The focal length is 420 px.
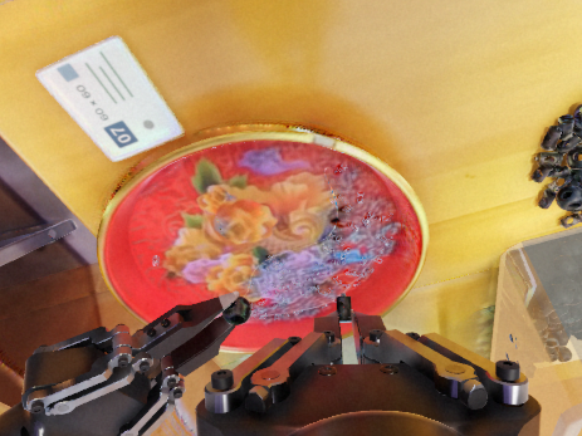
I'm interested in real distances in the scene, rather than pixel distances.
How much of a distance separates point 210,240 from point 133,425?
0.127 m

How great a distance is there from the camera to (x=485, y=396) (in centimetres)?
10.6

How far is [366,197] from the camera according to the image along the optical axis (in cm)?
28.4

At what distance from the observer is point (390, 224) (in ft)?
1.010

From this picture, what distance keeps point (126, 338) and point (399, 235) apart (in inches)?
7.77

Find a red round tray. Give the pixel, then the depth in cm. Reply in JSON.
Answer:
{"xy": [233, 194], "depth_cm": 27.9}

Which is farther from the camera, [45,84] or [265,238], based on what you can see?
[265,238]

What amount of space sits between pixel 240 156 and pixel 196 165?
0.028 meters

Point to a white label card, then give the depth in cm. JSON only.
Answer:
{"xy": [130, 119], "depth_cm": 24.0}

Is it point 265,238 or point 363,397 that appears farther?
point 265,238

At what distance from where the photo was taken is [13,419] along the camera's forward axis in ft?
0.819

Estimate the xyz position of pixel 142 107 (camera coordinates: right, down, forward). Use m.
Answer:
(-0.080, -0.060, 0.235)

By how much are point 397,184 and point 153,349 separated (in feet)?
0.568

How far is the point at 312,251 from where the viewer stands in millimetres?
319

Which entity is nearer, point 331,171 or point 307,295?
point 331,171

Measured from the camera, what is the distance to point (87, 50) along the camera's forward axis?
21.3 centimetres

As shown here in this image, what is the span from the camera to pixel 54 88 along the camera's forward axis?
0.738 ft

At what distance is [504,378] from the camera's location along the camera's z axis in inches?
4.19

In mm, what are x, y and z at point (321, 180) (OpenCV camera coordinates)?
(20, -25, 276)
